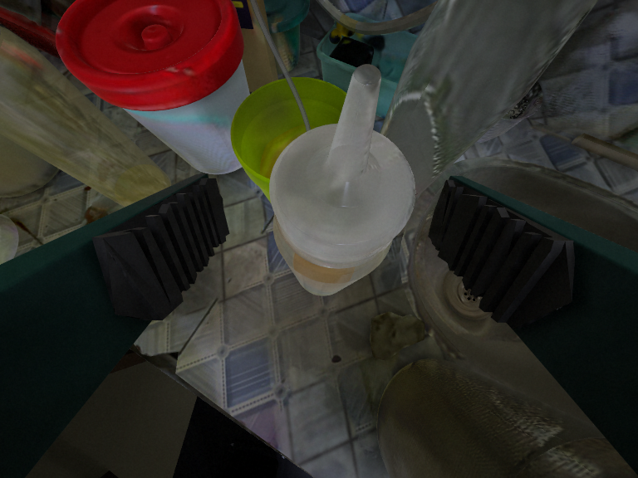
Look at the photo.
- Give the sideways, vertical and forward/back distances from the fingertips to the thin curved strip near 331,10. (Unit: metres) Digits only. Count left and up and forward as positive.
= [-0.010, 0.155, 0.365]
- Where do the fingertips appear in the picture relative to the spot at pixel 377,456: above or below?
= above
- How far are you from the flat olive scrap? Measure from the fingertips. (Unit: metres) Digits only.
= 0.243
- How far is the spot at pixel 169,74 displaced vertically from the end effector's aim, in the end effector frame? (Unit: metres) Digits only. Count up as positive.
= 0.057
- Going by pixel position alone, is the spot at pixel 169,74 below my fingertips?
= no
